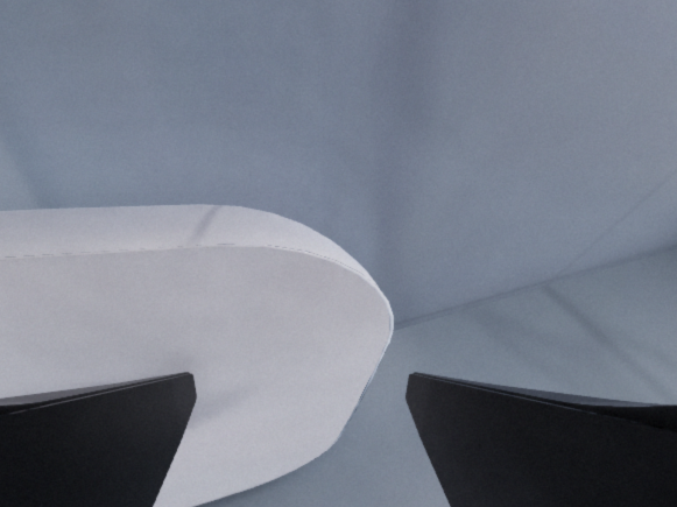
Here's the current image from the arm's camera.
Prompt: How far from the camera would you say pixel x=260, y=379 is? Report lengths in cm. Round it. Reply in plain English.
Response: The scene depth at pixel x=260, y=379 is 13 cm.

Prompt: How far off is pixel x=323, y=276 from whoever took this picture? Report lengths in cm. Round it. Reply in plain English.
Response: From the lens, pixel x=323, y=276 is about 9 cm away.

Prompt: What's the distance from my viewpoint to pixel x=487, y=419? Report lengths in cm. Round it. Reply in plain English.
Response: Looking through the camera, pixel x=487, y=419 is about 7 cm away.

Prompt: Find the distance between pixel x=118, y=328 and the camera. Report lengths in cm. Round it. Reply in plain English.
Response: The estimated depth of pixel x=118, y=328 from the camera is 8 cm.

